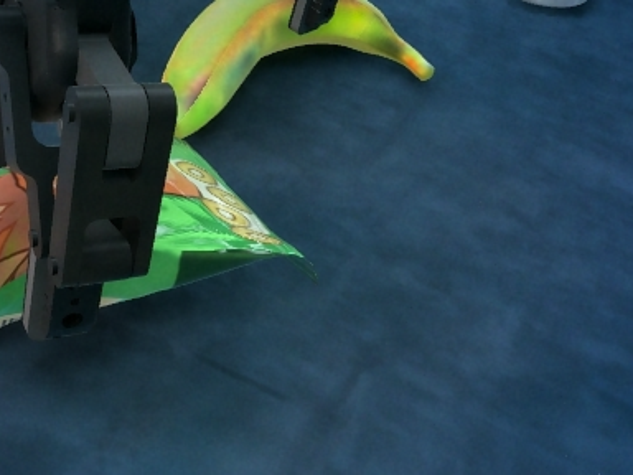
Of the surface at 520,243 and the surface at 366,5, the camera is farther from the surface at 366,5.
The distance from the camera to the surface at 434,216 comes out to 46 cm.
Looking through the camera, the surface at 612,50 is about 65 cm away.
